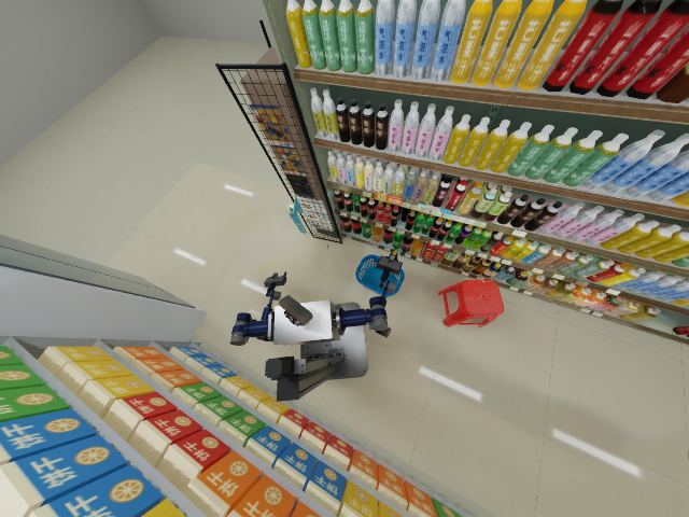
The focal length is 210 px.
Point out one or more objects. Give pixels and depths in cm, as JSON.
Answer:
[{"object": "red plastic stool", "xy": [468, 288], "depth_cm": 158.4}]

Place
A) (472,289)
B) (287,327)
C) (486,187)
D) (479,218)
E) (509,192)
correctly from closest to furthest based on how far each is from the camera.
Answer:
(287,327)
(509,192)
(486,187)
(479,218)
(472,289)

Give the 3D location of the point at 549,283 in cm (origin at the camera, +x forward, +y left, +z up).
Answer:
(163.4, -158.7, -19.6)

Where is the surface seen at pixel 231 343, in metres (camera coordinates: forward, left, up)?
(1.070, 0.571, -0.429)

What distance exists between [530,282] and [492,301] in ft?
1.540

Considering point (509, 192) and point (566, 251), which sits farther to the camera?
point (566, 251)

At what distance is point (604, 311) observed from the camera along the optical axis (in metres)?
1.650

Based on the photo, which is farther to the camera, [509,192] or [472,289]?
[472,289]

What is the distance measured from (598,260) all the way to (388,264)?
1.282 m

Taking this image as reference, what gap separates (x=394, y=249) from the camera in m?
2.087

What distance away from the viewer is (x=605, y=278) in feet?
4.316

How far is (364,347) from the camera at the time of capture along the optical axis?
1.612 metres

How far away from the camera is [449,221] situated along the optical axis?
143.9cm

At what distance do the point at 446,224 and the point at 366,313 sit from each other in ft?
2.953

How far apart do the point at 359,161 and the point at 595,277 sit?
1.682 metres

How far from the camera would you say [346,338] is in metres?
1.654

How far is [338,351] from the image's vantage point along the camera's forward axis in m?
1.611

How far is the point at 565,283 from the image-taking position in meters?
1.620
